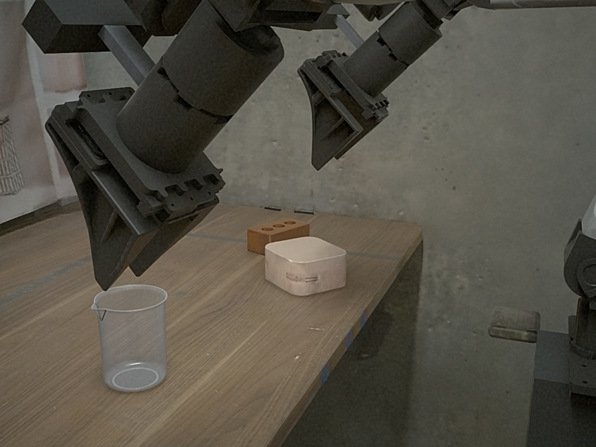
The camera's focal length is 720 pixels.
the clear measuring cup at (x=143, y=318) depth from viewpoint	0.74 metres
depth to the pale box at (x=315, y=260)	1.02 metres
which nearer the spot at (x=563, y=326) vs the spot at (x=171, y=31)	The spot at (x=171, y=31)
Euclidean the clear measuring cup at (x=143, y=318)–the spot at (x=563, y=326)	0.90 metres
